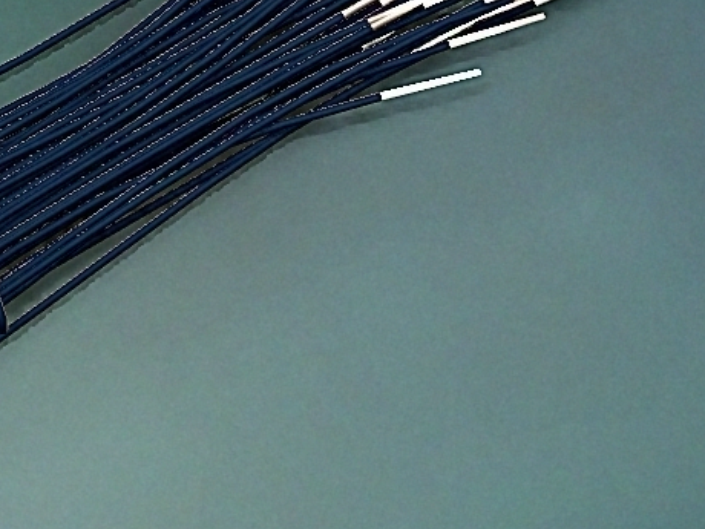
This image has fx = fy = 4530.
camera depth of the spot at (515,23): 22.9 in
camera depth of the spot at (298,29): 22.9 in
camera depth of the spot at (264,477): 22.0 in
